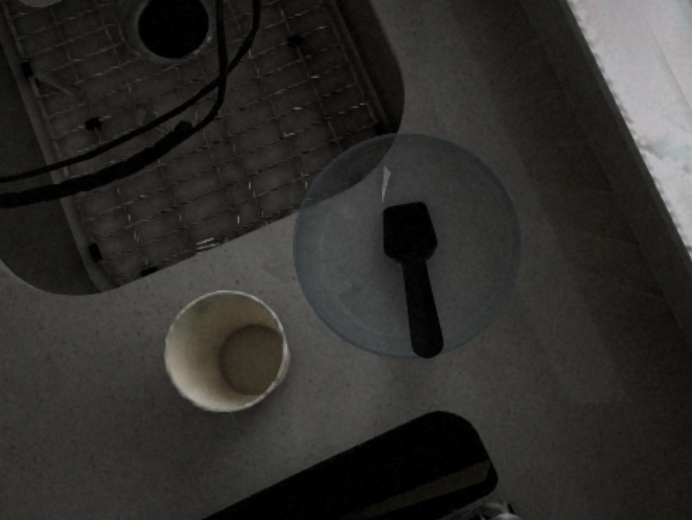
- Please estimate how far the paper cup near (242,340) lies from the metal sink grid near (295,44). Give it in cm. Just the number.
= 43.0
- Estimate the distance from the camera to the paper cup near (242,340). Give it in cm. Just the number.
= 72.2
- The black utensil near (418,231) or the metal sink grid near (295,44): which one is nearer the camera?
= black utensil
